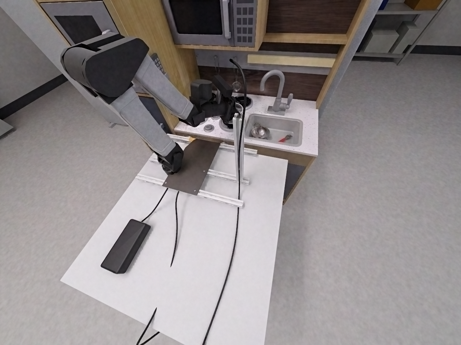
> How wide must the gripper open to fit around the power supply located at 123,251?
Around 63mm across.
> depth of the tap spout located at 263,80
Close to 636mm.
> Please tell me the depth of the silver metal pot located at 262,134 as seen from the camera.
Roughly 787mm from the viewpoint.
